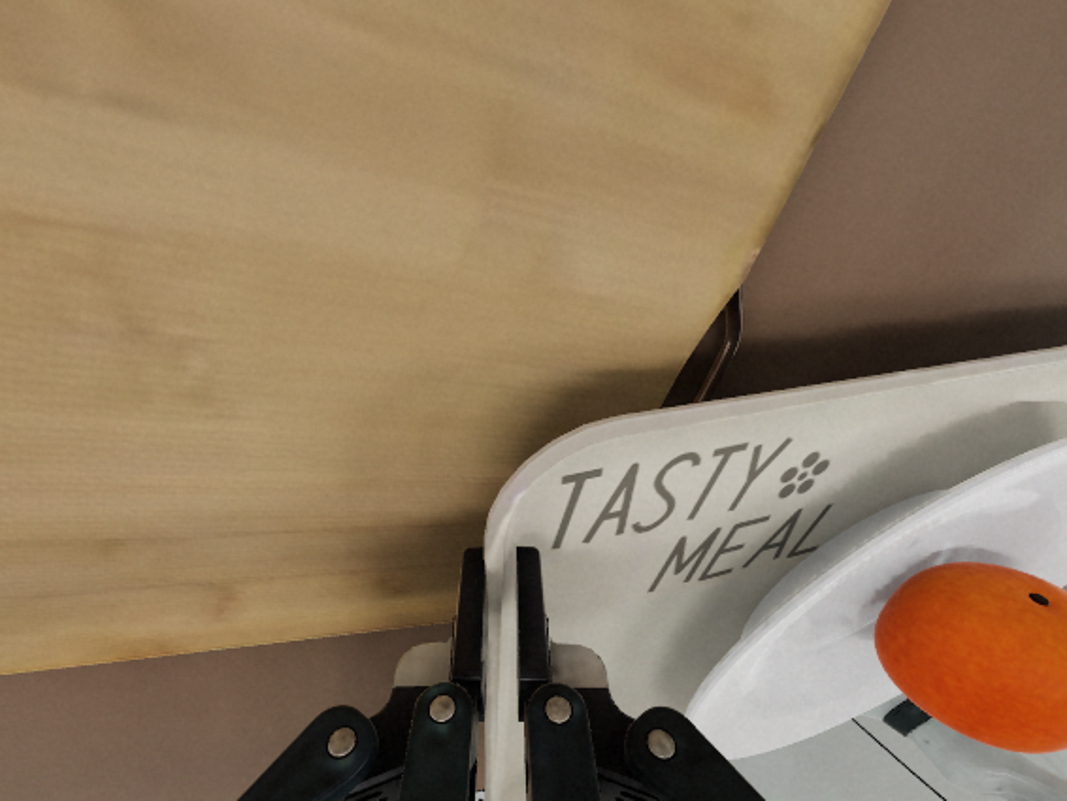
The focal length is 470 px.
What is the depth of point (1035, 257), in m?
0.201
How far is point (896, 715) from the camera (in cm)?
80.4
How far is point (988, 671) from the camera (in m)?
0.183
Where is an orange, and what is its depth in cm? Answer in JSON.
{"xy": [941, 626], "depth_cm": 19.6}
